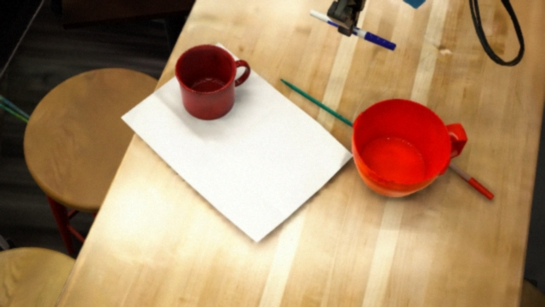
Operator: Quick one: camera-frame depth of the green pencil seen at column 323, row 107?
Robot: 42.0 inches
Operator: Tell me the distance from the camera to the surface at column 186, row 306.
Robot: 35.9 inches
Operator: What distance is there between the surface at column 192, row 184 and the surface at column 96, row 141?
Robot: 18.8 inches
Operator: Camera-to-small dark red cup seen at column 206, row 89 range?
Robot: 42.4 inches
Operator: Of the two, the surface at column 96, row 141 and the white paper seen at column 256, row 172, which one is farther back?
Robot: the surface at column 96, row 141
